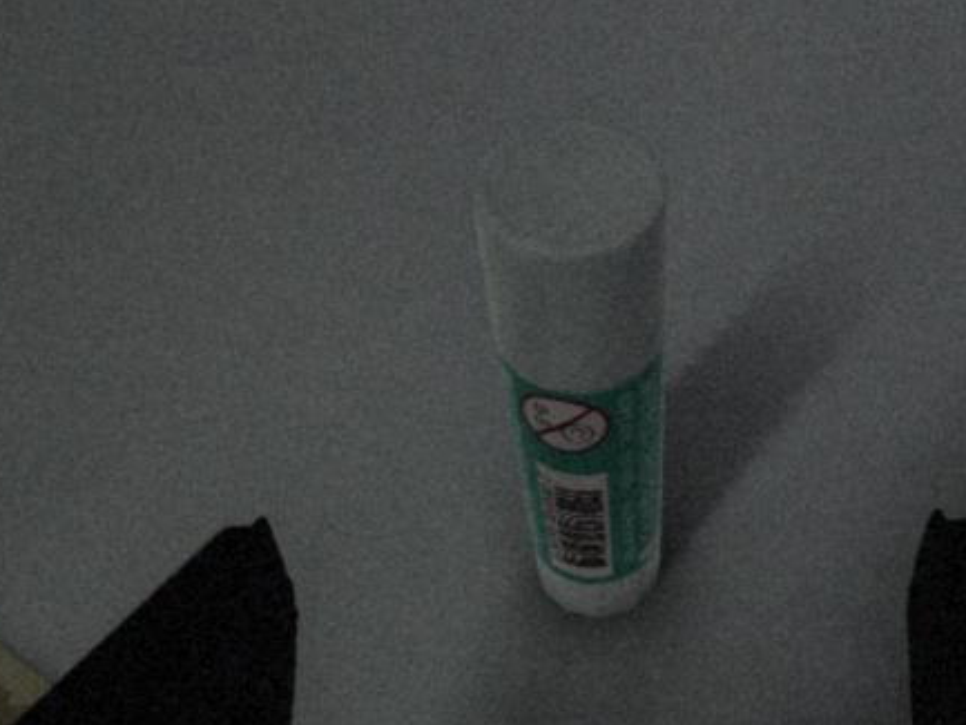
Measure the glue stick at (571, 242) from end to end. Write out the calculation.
Physical size ≈ 2.8 cm
Edges: (571, 118), (571, 389)
Size in pixels = 389 - 118 = 271 px
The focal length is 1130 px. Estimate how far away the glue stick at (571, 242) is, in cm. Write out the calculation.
Distance from the camera = focal length × physical size / size in pixels = 1130 × 2.8 / 271 = 11.7 cm
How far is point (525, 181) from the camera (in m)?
0.109
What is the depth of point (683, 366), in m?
0.199
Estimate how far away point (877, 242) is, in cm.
21.4
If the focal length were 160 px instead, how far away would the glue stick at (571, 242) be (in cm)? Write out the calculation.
Distance from the camera = focal length × physical size / size in pixels = 160 × 2.8 / 271 = 1.7 cm
